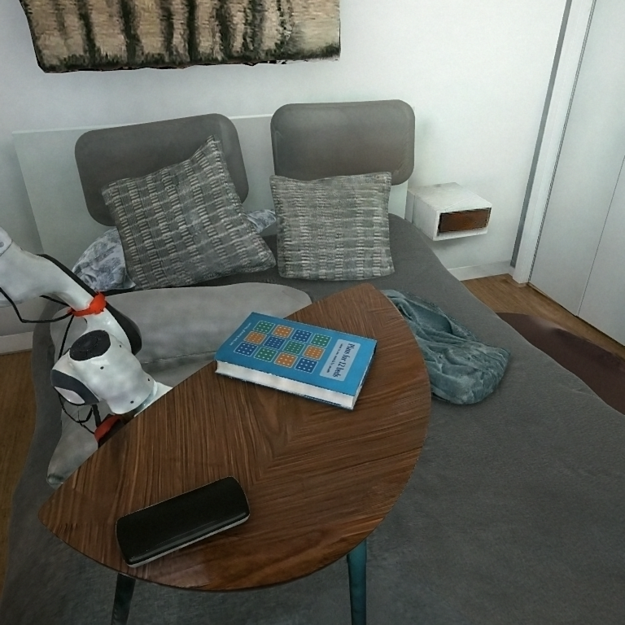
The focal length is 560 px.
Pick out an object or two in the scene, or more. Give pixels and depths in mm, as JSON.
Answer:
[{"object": "patterned pillow", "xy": [204, 231], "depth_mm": 1981}, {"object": "black glasses case", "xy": [184, 523], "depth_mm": 642}]

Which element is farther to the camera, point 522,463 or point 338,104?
point 338,104

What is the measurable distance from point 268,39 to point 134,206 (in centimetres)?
91.5

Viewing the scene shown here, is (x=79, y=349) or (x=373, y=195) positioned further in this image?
(x=373, y=195)

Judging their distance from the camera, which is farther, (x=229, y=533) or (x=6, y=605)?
(x=6, y=605)

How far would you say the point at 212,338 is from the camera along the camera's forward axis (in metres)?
1.479

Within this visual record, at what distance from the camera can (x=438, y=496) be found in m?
1.296

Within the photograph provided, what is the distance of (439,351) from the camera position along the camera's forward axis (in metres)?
1.657

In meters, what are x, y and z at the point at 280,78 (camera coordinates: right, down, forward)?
(-0.138, -1.008, 2.403)

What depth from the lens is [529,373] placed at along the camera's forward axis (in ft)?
5.557

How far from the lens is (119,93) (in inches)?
88.21

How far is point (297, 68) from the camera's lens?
240.4 centimetres

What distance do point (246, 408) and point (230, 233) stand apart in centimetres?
123.8

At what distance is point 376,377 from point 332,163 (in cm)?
163.7

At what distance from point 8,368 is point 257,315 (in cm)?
202.2

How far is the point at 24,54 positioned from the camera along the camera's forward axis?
6.813 feet

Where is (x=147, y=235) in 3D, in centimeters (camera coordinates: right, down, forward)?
(-58.5, -27.3, 198.1)

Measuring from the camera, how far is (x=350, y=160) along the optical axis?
241.4 cm
